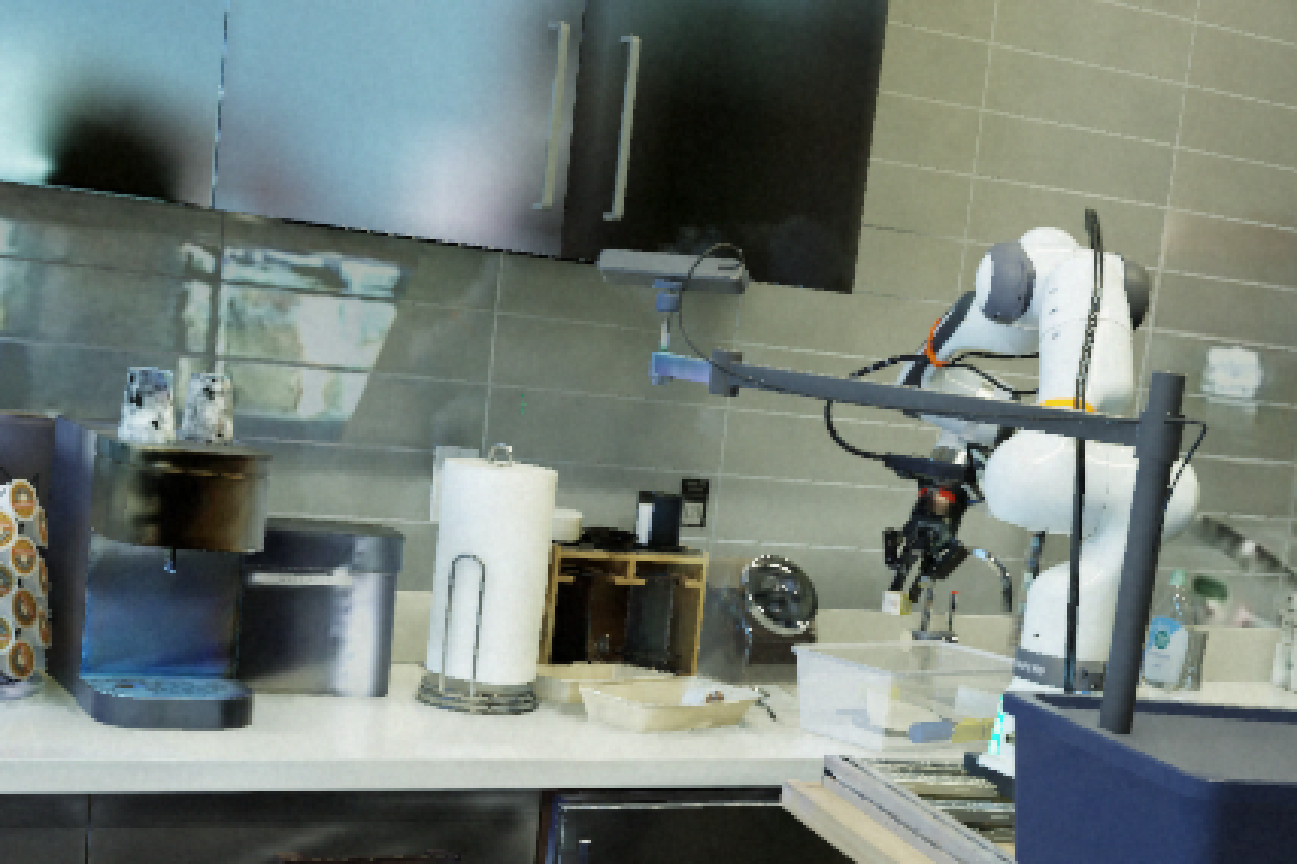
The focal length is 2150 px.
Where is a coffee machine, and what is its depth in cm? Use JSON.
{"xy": [180, 510], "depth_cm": 246.7}
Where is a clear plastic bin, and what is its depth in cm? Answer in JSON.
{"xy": [910, 689], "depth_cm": 288.1}
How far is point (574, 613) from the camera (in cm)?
314.1
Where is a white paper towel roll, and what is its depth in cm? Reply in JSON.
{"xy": [516, 516], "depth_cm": 278.5}
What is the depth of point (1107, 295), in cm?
254.3
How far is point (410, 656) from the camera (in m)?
3.129
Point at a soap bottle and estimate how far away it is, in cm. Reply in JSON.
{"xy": [1177, 619], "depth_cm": 373.7}
